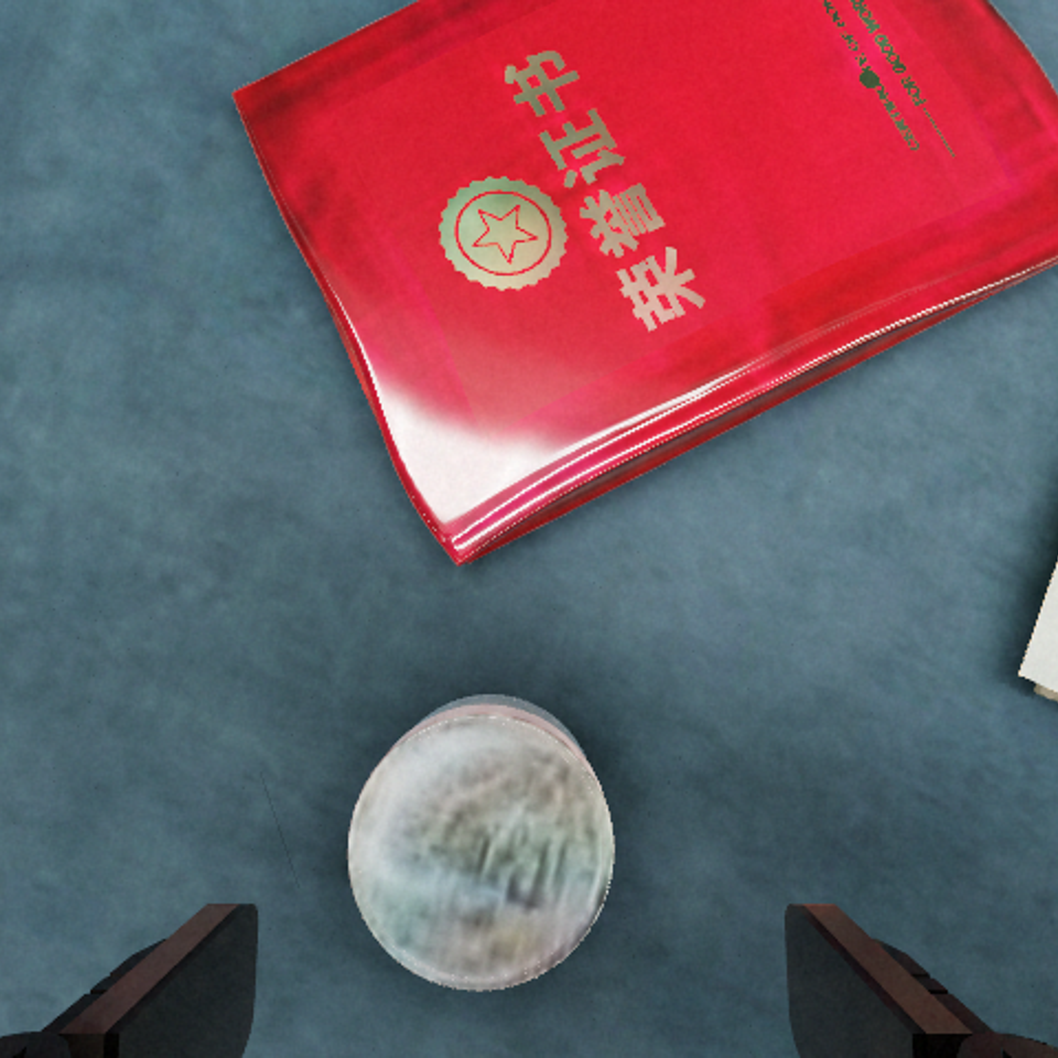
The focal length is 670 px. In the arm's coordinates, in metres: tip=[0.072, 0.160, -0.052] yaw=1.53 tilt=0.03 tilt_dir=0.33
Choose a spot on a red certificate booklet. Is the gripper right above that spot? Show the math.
Red certificate booklet: pixel (666, 164)
Spot straight below the gripper: (522, 864)
Offset right in the image ≈ 0.041 m
Offset up in the image ≈ 0.184 m
Image right, in the arm's axes = (cos(yaw), sin(yaw)) = (cos(1.53), sin(1.53)) = (0.041, 0.999)
Image up, in the arm's axes = (-sin(yaw), cos(yaw)) = (-0.999, 0.041)
Move = offset right × image right + offset up × image up = 0.041 × (0.041, 0.999) + 0.184 × (-0.999, 0.041) = (-0.182, 0.049) m
Goal = tip + move = (0.072, 0.160) + (-0.182, 0.049) = (-0.110, 0.209) m
Distance to move = √((-0.182)² + 0.049²) = 0.188 m
Lined up (within 0.02 m)? 0.188 ≥ 0.02, so no
